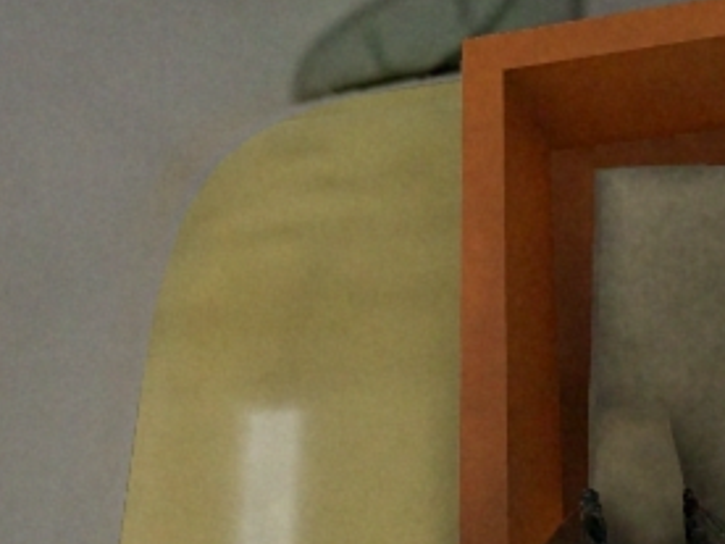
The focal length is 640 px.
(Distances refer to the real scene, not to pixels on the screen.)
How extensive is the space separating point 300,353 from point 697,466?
10.4 centimetres

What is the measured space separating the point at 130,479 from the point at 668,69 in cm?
15.8

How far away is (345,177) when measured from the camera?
0.580 ft

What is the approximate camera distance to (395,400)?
0.154m

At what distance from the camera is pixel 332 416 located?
0.161 m

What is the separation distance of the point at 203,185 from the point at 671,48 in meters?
0.134

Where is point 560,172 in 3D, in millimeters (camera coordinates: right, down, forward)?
(46, -23, 142)

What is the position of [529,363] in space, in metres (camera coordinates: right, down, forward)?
(0.030, 0.017, 0.113)

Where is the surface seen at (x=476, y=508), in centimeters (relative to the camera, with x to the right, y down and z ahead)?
(1.8, 3.6, 9.8)

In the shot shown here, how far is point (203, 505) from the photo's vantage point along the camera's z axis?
17.2 centimetres

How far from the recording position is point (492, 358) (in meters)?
0.103

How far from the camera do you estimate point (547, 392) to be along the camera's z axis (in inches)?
4.79

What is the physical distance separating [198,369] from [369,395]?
4.8 cm

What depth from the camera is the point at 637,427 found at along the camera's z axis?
81mm

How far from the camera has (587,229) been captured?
0.443 feet

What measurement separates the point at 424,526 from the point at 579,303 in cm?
5.9

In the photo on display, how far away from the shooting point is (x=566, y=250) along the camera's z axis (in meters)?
0.136
